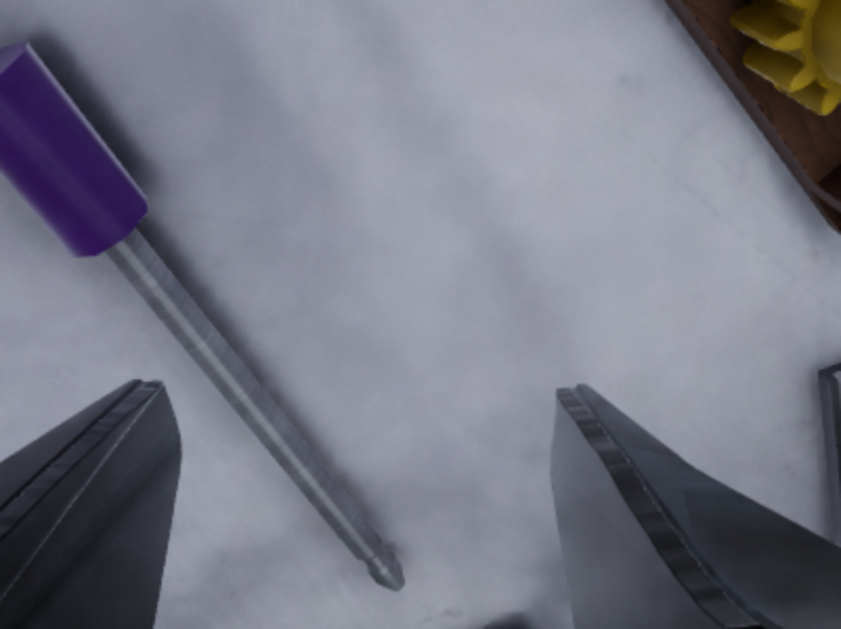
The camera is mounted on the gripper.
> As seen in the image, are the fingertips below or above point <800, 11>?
Below.
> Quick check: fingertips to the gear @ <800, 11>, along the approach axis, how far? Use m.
0.101
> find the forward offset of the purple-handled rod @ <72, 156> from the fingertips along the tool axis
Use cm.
8.1
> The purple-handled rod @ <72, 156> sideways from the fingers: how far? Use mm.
56 left
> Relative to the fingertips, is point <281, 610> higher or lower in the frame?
Lower.
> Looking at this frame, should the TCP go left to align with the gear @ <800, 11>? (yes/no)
No.
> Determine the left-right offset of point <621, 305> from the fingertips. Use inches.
2.4 right
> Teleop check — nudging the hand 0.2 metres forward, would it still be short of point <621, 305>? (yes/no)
No.
